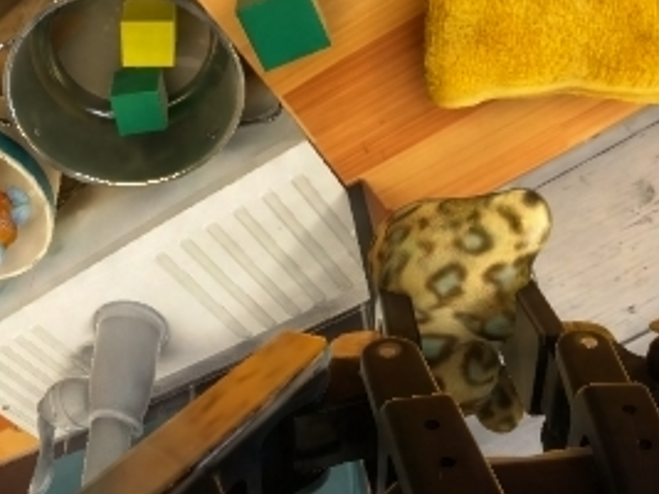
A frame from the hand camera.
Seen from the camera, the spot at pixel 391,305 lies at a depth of 6 inches.
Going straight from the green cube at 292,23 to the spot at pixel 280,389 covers 7 inches.
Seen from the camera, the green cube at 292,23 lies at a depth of 9 inches.
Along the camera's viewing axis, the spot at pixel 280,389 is 4 inches out.
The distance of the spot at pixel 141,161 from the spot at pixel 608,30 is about 11 inches.
